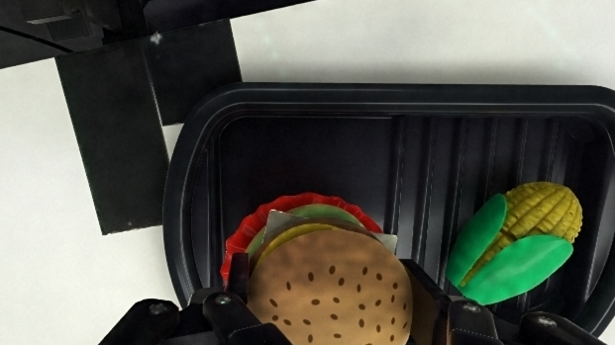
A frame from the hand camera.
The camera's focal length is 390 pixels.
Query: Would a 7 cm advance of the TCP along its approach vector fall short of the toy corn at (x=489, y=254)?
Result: nope
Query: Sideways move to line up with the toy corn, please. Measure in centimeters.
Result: Should be 9 cm right.
